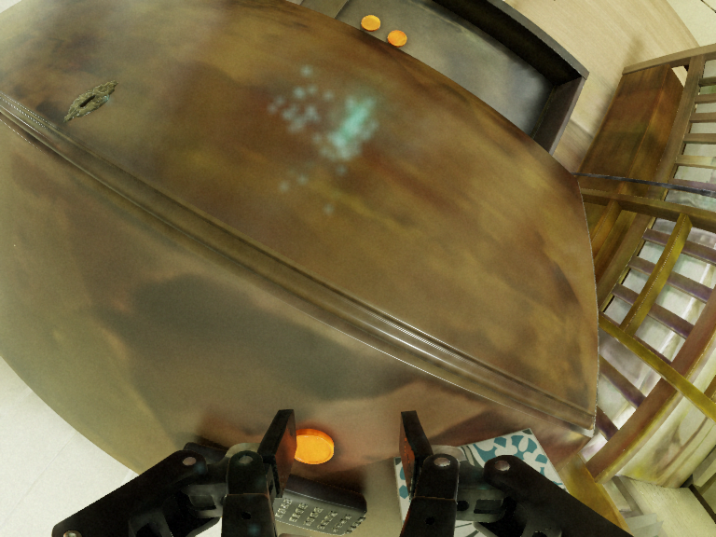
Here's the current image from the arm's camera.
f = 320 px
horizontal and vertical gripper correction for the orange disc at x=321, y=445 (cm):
left by 2, then down by 5
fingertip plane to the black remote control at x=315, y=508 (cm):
5
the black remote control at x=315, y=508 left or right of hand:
left
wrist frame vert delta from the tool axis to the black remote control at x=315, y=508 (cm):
down by 11
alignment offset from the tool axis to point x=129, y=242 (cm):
left by 13, then up by 9
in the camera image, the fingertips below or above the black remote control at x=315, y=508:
above
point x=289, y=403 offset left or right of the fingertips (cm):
left by 4
